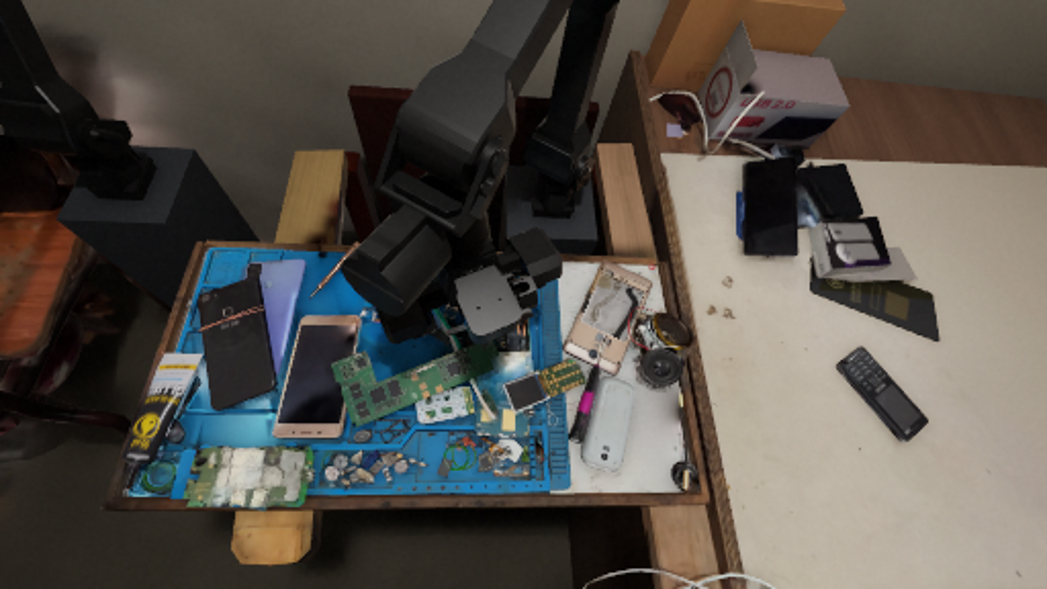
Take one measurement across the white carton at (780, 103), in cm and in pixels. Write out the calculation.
Actual size ≈ 21.5 cm
Opposite edges: (709, 72), (829, 125)
Apparent size = sqrt((829 - 709)^2 + (125 - 72)^2) = 131 px
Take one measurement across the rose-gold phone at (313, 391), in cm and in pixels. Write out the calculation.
Actual size ≈ 15.3 cm
Opposite edges: (306, 439), (326, 315)
Apparent size = sqrt((326 - 306)^2 + (439 - 315)^2) = 126 px
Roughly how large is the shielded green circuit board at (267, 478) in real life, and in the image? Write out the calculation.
Actual size ≈ 12.9 cm
Opposite edges: (188, 478), (312, 478)
Apparent size = 312 - 188 = 124 px
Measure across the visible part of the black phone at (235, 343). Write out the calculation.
Actual size ≈ 7.6 cm
Opposite edges: (204, 349), (269, 338)
Apparent size = sqrt((269 - 204)^2 + (349 - 338)^2) = 66 px
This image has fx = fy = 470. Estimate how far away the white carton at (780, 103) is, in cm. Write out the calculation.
Depth = focal length * actual size / apparent size = 470 * 21.5 / 131 = 77.1 cm
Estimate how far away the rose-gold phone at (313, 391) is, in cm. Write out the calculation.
Depth = focal length * actual size / apparent size = 470 * 15.3 / 126 = 57.1 cm
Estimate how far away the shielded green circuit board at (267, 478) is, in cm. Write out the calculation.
Depth = focal length * actual size / apparent size = 470 * 12.9 / 124 = 48.9 cm
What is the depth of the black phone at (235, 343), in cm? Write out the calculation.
Depth = focal length * actual size / apparent size = 470 * 7.6 / 66 = 54.1 cm
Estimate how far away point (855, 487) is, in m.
0.593
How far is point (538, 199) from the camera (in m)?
0.716
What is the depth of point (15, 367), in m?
0.833
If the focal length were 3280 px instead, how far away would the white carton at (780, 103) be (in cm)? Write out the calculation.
Depth = focal length * actual size / apparent size = 3280 * 21.5 / 131 = 538.3 cm
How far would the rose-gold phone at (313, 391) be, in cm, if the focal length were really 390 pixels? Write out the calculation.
Depth = focal length * actual size / apparent size = 390 * 15.3 / 126 = 47.4 cm
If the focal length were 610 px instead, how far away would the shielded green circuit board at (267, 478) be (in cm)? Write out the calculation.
Depth = focal length * actual size / apparent size = 610 * 12.9 / 124 = 63.5 cm
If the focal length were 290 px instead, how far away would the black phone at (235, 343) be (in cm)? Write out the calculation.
Depth = focal length * actual size / apparent size = 290 * 7.6 / 66 = 33.4 cm
